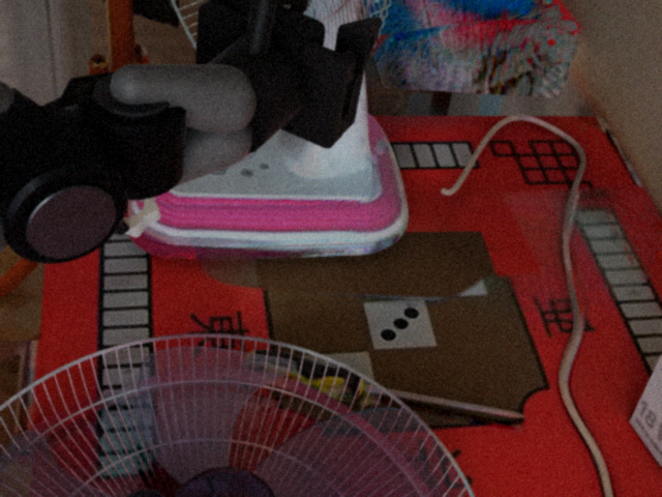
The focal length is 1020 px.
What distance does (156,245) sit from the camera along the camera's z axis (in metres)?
1.014

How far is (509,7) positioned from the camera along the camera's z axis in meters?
1.316

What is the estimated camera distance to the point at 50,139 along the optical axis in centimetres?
49.9

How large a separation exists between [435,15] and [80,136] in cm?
84.1

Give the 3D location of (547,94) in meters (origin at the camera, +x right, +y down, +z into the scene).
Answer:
(0.297, -0.210, 1.390)

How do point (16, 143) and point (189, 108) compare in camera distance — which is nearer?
point (16, 143)

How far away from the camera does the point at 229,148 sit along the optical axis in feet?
1.897

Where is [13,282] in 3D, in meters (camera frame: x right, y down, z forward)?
(-0.555, 0.059, 1.779)

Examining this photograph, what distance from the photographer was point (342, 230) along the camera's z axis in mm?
1041

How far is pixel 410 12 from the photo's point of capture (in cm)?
125.7

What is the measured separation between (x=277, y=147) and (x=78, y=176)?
61.5 cm

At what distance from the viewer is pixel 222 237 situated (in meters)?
1.022

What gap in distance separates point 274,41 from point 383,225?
470 mm

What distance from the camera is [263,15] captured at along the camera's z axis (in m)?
0.572

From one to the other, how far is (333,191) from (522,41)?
42.5cm

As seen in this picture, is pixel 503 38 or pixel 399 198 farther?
pixel 503 38

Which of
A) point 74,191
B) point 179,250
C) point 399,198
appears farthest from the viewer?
point 399,198
